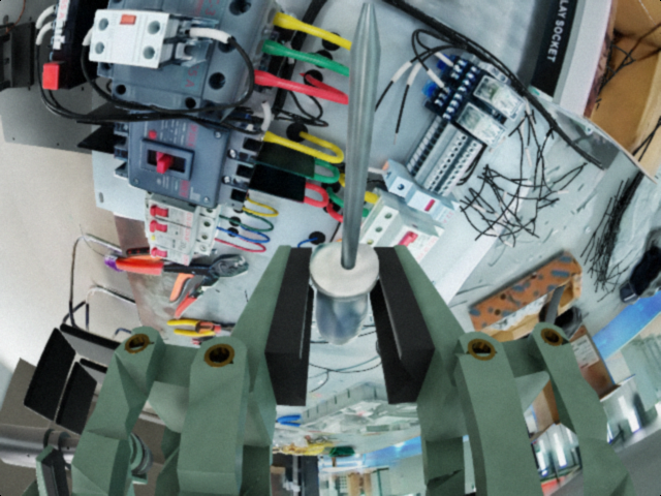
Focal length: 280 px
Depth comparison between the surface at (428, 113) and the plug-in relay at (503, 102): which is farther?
The surface at (428, 113)

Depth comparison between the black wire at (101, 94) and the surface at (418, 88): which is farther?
The surface at (418, 88)

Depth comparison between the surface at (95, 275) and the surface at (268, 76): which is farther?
The surface at (95, 275)

